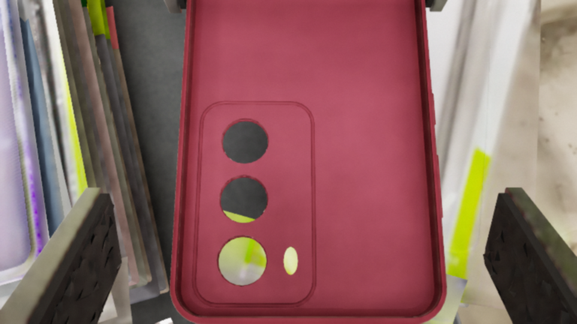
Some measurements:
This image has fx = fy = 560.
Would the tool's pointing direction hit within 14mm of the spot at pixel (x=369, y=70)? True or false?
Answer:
false
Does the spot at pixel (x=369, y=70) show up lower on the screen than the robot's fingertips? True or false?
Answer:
False.
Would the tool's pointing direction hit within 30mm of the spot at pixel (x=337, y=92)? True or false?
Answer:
true
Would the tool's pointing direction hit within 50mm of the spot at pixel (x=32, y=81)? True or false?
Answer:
false
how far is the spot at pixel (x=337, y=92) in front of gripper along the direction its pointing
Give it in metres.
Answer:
0.05m from the fingertips.
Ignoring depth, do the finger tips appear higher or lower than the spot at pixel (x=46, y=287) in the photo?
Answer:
The finger tips are higher in the photo.
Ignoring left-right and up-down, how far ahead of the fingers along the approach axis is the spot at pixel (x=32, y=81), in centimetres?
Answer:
About 12cm, forward only.
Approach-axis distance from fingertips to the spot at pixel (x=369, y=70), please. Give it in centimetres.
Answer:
6cm from the fingertips.
